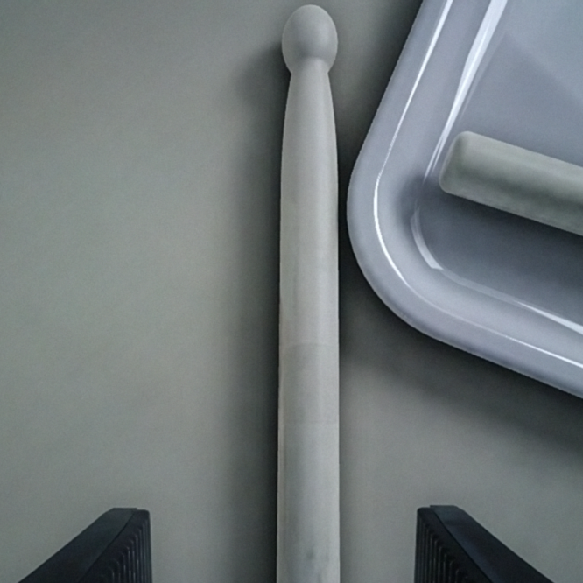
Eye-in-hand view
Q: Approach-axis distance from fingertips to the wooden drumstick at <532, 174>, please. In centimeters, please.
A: 5.7
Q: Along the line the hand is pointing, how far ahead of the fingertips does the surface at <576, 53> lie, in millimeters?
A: 90
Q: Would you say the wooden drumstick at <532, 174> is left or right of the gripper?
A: right
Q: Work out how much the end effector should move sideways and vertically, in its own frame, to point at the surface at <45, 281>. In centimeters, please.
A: 6.0 to the left / 3.5 up
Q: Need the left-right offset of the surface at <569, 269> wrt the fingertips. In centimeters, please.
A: 7.3 to the right
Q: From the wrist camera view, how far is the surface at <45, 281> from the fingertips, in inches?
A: 3.8
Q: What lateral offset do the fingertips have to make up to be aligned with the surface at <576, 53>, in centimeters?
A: 7.9 to the right
